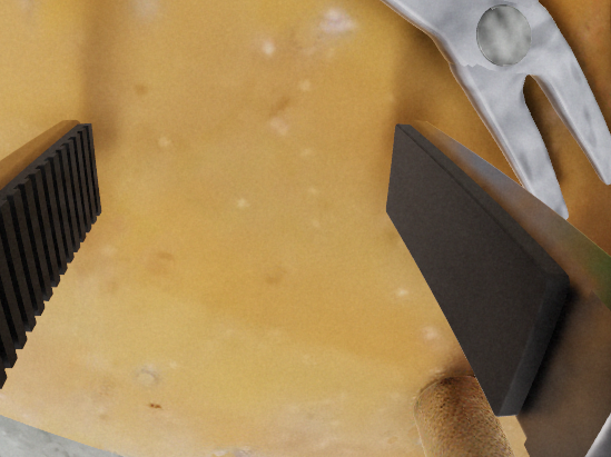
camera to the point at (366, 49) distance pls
102 mm
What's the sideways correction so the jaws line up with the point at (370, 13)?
Right by 27 mm
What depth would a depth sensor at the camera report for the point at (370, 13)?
98 mm
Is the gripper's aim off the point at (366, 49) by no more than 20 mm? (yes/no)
No
